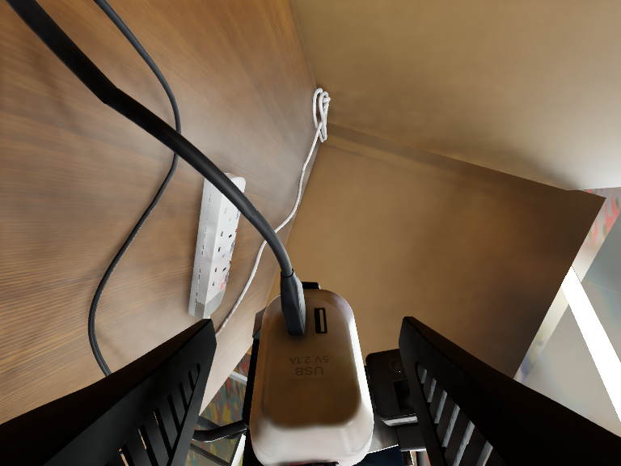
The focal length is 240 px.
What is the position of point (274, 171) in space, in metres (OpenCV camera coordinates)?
(-0.070, -0.118, 0.462)

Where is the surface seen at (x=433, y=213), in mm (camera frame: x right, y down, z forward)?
(373, -58, 722)

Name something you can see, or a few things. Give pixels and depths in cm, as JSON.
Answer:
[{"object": "black charger cable", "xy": [123, 104], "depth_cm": 4.3}, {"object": "white power cord", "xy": [256, 261], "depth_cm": 53.5}, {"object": "white power strip", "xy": [209, 270], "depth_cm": 30.2}]

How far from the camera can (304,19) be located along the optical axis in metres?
0.34

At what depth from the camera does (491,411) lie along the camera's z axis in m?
0.05

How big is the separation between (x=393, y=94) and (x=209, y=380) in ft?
2.36

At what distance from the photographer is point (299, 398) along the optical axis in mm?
85

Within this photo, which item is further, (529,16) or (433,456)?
(529,16)

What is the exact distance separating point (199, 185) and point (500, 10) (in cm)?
35.7

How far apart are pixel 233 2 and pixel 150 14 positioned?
9.7 centimetres

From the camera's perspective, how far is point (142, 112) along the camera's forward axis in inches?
1.76

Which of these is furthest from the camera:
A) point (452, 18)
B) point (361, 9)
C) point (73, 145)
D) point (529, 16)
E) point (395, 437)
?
point (361, 9)

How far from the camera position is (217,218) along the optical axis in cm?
27.6

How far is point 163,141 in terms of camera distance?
48mm

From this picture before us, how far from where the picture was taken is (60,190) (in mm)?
141

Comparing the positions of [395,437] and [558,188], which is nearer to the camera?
[395,437]

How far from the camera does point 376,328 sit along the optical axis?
0.79 m

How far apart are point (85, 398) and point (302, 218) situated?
74.4cm
